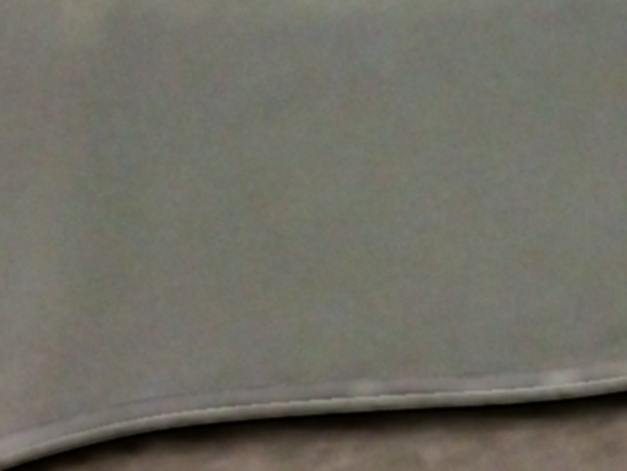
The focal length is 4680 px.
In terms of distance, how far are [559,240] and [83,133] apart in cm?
6.6

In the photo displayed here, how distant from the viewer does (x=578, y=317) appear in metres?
0.605

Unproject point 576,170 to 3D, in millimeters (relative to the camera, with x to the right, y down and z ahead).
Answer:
(35, -9, 622)

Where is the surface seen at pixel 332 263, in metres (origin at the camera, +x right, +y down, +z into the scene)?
(0.002, 0.004, 0.612)

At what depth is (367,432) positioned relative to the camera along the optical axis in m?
0.599

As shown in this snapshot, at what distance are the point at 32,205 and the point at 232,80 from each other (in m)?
0.034

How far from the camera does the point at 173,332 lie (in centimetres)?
60.4

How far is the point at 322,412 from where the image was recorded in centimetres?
59.6

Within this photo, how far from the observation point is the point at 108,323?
1.987 ft

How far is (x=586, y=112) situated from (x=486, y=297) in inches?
1.38

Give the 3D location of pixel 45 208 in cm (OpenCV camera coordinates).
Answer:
(-3.5, -0.4, 61.9)

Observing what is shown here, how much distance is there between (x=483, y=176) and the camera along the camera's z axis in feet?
2.039

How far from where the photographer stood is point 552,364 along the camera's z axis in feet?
1.968

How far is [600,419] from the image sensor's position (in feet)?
1.969

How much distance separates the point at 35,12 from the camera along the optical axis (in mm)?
642
